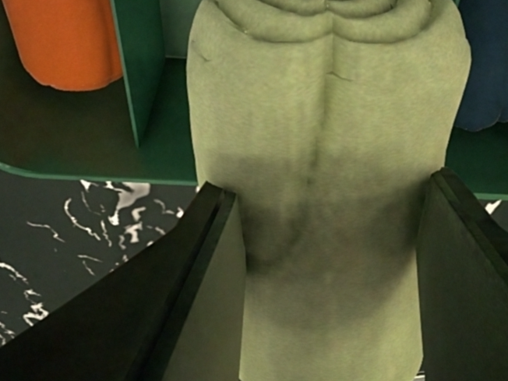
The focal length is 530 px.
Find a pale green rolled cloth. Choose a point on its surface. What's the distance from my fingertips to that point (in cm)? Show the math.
Where the fingertips would meet: pixel (325, 242), depth ≈ 11.2 cm
Pale green rolled cloth: pixel (358, 117), depth ≈ 8.0 cm
Ahead = object depth - fingertip depth = 8.0 - 11.2 = -3.2 cm
Right of the fingertips ≈ 0.4 cm
Down from the fingertips ≈ -2.2 cm
Distance = sqrt(ahead^2 + right^2 + down^2) = sqrt((-3.2)^2 + 0.4^2 + (-2.2)^2) = 3.9 cm
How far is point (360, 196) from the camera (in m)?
0.090
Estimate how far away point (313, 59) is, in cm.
7.7
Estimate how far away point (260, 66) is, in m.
0.077
